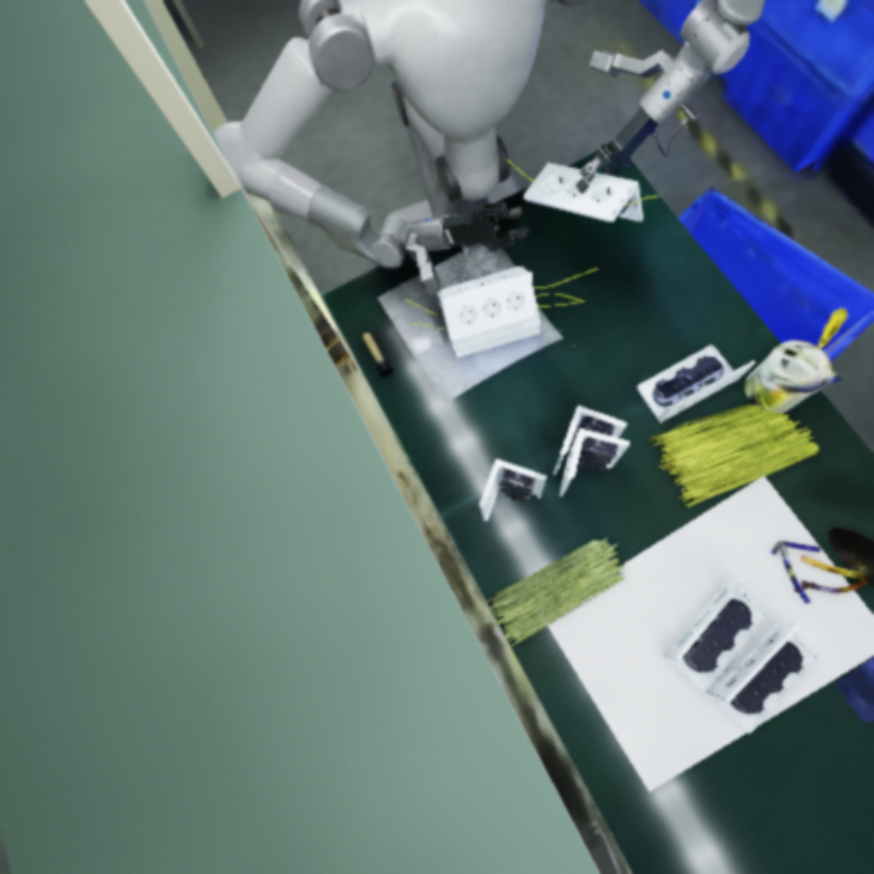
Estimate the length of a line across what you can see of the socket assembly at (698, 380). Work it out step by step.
Real span ≈ 8.6 cm
Opposite edges: (686, 358), (707, 395)
Apparent span = √((707 - 686)² + (395 - 358)²) = 43 px
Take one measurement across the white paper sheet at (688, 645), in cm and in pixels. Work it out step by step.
Real span ≈ 41.1 cm
Opposite edges: (595, 703), (791, 582)
Apparent span = √((791 - 595)² + (703 - 582)²) = 230 px
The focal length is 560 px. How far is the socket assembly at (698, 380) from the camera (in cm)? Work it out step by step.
Distance = focal length × real span / apparent span = 560 × 8.6 / 43 = 112.0 cm
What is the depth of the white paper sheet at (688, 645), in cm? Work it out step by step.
Distance = focal length × real span / apparent span = 560 × 41.1 / 230 = 100.1 cm
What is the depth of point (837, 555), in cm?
99.9
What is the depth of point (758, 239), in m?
1.405
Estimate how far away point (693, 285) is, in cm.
118.0
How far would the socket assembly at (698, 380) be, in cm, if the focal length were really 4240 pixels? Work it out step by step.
Distance = focal length × real span / apparent span = 4240 × 8.6 / 43 = 848.0 cm
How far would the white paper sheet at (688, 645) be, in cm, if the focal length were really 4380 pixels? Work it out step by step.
Distance = focal length × real span / apparent span = 4380 × 41.1 / 230 = 782.7 cm
